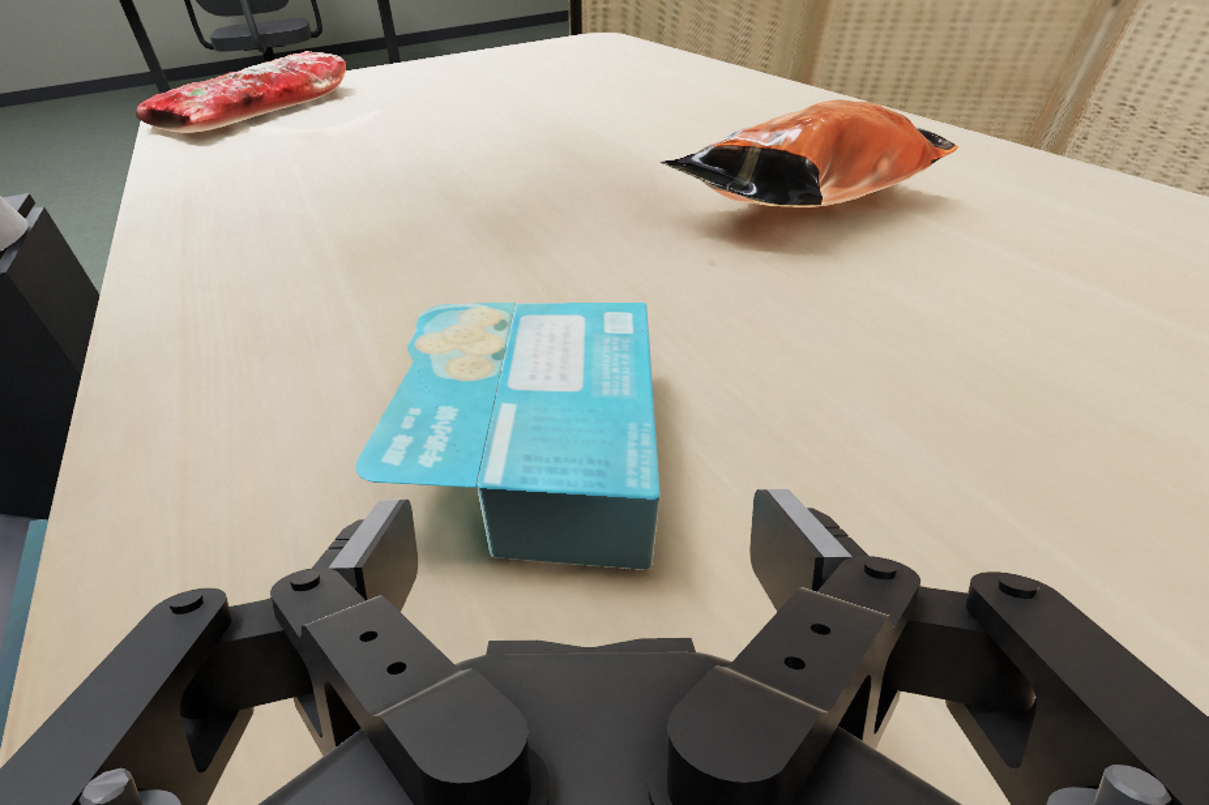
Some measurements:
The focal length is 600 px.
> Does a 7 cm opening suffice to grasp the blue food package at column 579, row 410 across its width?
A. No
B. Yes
A.
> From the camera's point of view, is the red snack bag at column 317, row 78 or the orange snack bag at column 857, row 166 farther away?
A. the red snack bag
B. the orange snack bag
A.
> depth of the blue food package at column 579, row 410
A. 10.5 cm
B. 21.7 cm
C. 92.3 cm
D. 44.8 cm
B.
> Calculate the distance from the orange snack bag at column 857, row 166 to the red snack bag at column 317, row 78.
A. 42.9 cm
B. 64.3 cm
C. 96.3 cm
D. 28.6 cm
B.
